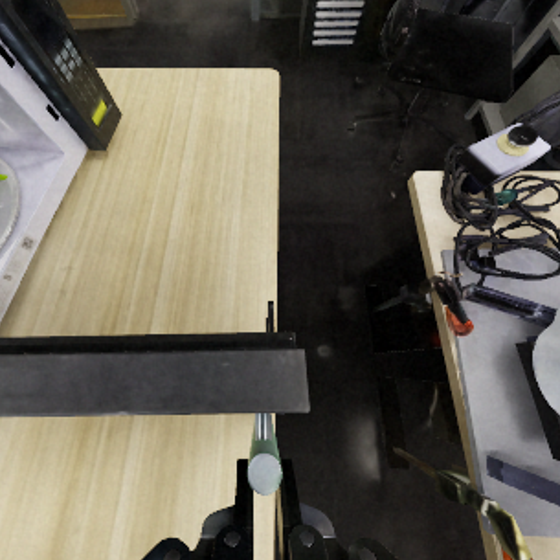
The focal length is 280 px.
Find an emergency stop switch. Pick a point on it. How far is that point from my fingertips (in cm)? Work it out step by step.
Where the fingertips would meet: pixel (264, 476), depth ≈ 13.8 cm
Emergency stop switch: pixel (518, 138), depth ≈ 46.1 cm
Forward = object depth - fingertip depth = 46.1 - 13.8 = 32.3 cm
Right of the fingertips ≈ 43.2 cm
Down from the fingertips ≈ -28.7 cm
Total distance = √(forward² + right² + down²) = √(32.3² + 43.2² + (-28.7)²) = 61.1 cm
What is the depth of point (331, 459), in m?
1.032
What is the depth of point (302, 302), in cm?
126.7
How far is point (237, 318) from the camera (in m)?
0.370
